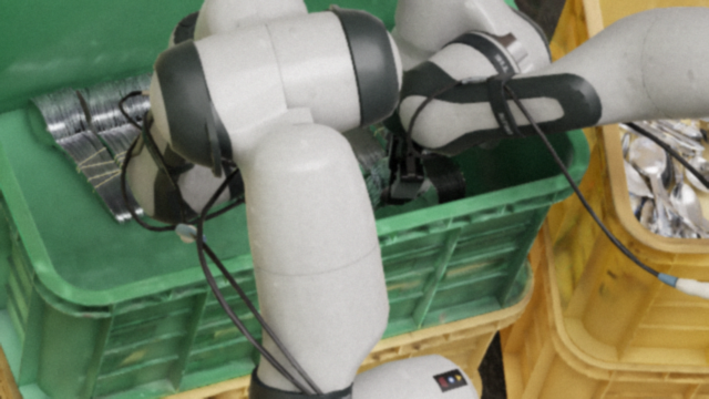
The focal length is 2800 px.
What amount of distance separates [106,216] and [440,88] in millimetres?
534

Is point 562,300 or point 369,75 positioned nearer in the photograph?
point 369,75

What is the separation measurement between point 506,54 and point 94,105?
22.67 inches

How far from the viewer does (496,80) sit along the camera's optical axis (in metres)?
2.782

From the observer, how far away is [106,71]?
10.704ft

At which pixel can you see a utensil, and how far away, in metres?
(679, 136), 3.373 metres

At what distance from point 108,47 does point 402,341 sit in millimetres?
481

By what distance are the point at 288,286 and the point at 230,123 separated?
0.482 ft

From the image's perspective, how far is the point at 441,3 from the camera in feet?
9.469

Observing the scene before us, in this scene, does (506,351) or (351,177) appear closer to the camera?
(351,177)

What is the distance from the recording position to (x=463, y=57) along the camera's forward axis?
2864 millimetres

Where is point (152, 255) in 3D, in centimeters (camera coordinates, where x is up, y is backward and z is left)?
(-6.3, -317.3, 22.9)

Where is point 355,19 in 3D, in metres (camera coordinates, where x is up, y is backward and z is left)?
(0.155, -2.414, 0.000)

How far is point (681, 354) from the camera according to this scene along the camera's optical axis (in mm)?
3227

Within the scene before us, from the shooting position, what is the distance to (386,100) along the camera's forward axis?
7.915 feet

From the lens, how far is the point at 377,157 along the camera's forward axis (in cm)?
329.4

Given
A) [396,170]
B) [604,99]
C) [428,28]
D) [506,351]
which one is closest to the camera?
[604,99]

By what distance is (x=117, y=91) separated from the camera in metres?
3.245
